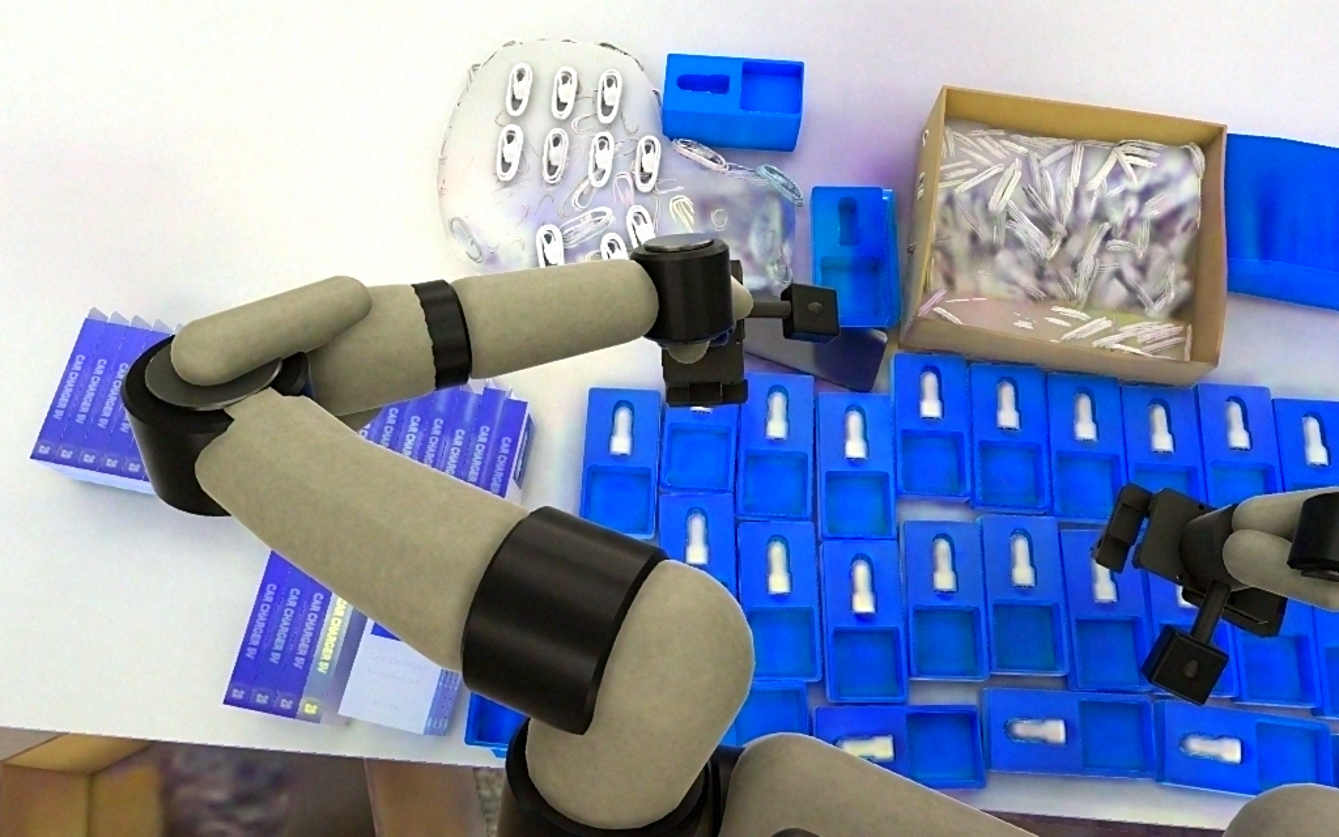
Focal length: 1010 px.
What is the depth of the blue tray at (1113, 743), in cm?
99.8
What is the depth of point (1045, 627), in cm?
105.1
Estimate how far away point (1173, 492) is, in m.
0.749
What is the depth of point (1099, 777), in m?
1.007
